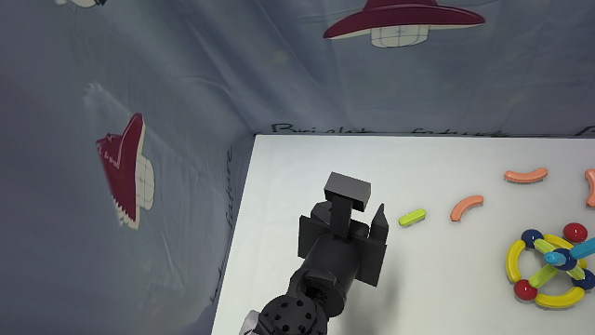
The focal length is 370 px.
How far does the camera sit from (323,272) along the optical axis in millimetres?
361

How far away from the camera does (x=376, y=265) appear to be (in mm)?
415

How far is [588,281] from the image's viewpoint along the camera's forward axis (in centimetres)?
59.6

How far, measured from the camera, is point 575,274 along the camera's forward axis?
0.585m

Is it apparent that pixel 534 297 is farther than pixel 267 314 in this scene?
Yes

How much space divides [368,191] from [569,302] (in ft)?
1.542

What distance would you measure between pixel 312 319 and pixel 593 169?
65.5 centimetres

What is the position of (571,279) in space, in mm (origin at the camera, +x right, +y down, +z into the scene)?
(452, 185, 616)

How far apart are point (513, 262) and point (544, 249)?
0.177 feet

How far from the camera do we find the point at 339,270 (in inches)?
15.02

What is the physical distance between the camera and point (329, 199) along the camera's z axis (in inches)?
15.36

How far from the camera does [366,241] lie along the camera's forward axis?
404 millimetres

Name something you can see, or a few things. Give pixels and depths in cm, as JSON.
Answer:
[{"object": "lime green cylinder", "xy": [415, 218], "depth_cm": 71.9}, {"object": "orange curved cylinder", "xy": [476, 199], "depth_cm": 70.7}]

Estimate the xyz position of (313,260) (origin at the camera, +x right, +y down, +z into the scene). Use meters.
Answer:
(0.017, 0.097, 0.389)

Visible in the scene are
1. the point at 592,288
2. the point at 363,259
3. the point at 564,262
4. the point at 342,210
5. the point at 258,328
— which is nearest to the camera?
the point at 258,328

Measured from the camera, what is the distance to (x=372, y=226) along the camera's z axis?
0.427 metres

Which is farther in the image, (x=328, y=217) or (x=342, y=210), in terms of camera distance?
(x=328, y=217)

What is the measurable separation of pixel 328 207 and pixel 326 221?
0.021 m
